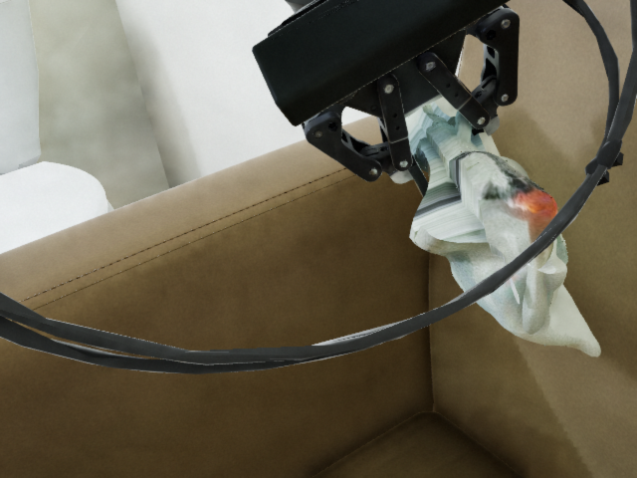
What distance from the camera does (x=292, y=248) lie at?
526 mm

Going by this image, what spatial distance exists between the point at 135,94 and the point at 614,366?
5.273ft

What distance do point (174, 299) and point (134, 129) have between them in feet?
4.828

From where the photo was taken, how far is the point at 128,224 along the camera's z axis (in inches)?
19.87

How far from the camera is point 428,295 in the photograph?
2.062 feet

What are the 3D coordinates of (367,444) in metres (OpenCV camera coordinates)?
(0.045, 0.188, 0.639)

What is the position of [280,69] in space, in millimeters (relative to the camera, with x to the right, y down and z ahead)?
(-16, -73, 300)

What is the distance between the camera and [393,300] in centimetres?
60.6

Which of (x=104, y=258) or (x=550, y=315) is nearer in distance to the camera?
(x=550, y=315)

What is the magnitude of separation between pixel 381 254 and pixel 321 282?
6.0cm

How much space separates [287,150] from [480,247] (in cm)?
24.4

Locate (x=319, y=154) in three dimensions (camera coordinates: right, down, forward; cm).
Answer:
(0.1, -6.8, 56.9)

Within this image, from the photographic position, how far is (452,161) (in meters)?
0.403

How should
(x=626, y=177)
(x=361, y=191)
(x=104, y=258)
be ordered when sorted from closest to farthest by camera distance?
1. (x=626, y=177)
2. (x=104, y=258)
3. (x=361, y=191)

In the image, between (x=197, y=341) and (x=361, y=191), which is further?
(x=361, y=191)

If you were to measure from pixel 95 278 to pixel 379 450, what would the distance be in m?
0.309

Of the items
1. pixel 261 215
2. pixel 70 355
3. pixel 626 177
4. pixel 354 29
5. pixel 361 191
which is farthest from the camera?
pixel 361 191

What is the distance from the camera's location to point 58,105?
68.41 inches

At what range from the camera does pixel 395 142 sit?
0.425 meters

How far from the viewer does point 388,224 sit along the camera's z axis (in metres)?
0.573

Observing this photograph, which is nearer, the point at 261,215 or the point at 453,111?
the point at 453,111

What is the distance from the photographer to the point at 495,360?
0.556 meters

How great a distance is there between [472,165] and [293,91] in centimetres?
12.9
